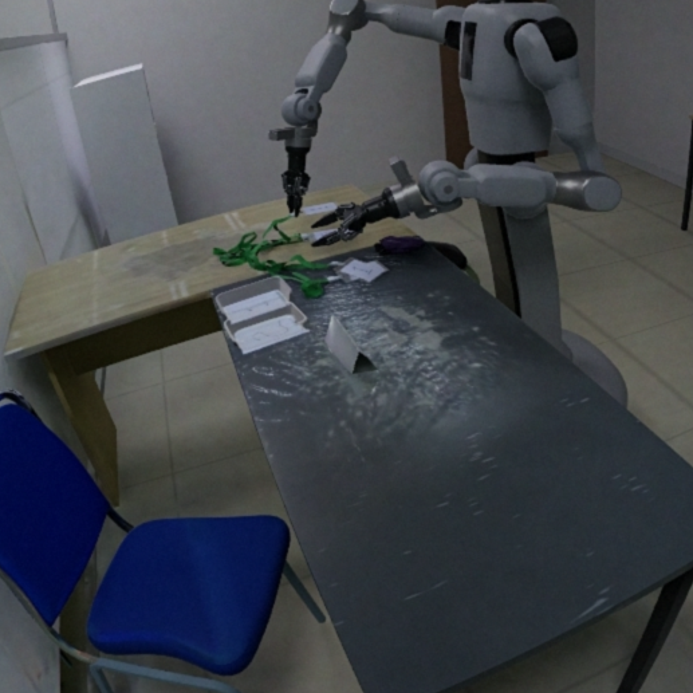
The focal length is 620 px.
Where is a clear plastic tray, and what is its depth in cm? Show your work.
Position in the image: (291, 318)
Edge pixels: (230, 338), (304, 313)
Size in the image = √((304 − 230)² + (338 − 313)²) = 78 px
Real size ≈ 17.2 cm
Distance = focal length × real size ÷ size in the image = 620 × 17.2 ÷ 78 = 136.7 cm
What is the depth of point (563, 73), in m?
1.125
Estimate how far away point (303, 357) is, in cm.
124.7
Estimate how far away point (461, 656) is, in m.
0.690
